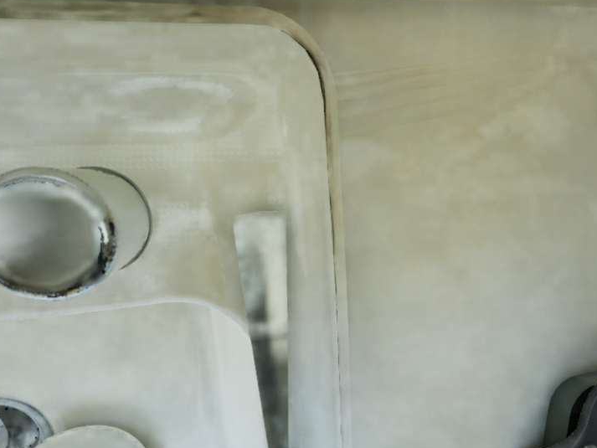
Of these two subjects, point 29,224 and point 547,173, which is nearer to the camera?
point 29,224

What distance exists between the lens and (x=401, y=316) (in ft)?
0.652

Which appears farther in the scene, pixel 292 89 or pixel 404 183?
pixel 404 183

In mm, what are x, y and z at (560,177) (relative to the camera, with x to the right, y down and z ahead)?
(168, -28, 226)

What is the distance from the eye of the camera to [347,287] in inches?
7.30

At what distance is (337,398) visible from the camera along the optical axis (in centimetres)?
17.7

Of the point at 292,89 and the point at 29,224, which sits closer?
the point at 29,224

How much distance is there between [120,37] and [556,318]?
31.3 centimetres

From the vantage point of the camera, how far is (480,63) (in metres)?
0.199

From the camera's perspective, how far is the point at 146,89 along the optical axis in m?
0.132

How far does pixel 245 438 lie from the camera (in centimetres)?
22.8

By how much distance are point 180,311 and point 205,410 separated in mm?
124

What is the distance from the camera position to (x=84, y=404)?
30.7 cm

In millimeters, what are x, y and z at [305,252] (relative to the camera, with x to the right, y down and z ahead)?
(2, 15, 156)

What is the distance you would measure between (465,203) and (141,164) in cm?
18.5

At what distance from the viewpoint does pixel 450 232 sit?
0.204 meters

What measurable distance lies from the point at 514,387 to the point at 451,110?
0.656 ft

